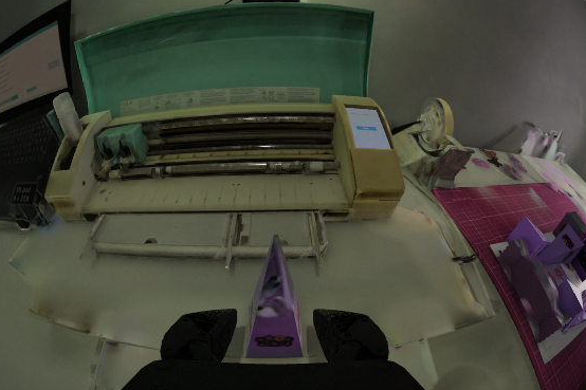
Input: Relative to the gripper, is the clear tape dispenser at (444, 169) on the left? (Y/N)
Output: N
Input: For the gripper to line up with the cream cutting machine at (215, 132), what vertical move in the end effector's frame is needed, in cm?
Output: 23.1 cm up
Input: I want to know how far the clear tape dispenser at (444, 169) is from the camera. Give it in cm.
Output: 38.9 cm
Input: you're the gripper. is the surface at (205, 81) less than 30 cm from your fingertips? (Y/N)
Output: N
Input: Please report the distance between the lens and the cream cutting machine at (215, 132). Give it in cm.
Output: 42.2 cm
Input: Do the fingers need to come up or go down in the wrist cam's view to aim at the surface at (199, 125)?
Output: Up
Input: What translation of the gripper, in its own frame, lands the fingertips on the surface at (202, 121), in cm?
Output: 12.0 cm to the left, 24.2 cm up and 18.3 cm forward
Input: how far forward must the claw go to be level with the surface at (199, 125)
Give it in cm.
Output: 18.7 cm
